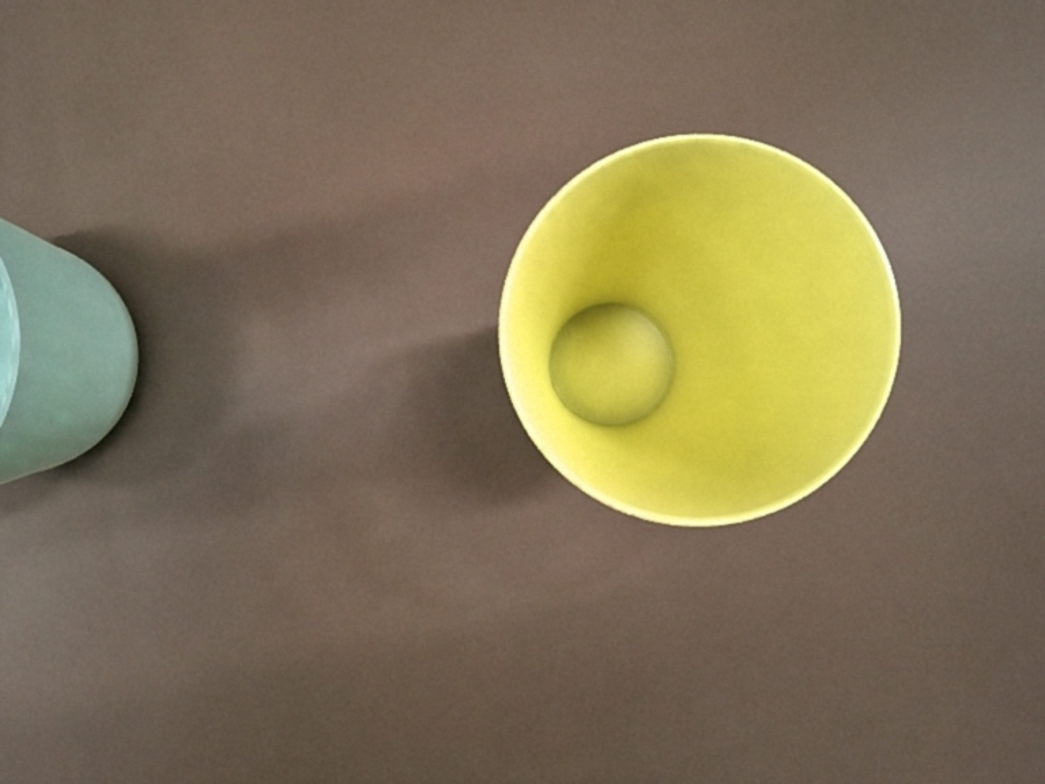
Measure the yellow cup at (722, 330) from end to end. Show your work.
True span ≈ 7.7 cm
Endpoints: (499, 330), (900, 330)
Apparent span = 900 − 499 = 401 px
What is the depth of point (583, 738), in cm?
15.3
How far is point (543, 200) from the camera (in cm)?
15.5
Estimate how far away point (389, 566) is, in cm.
15.7
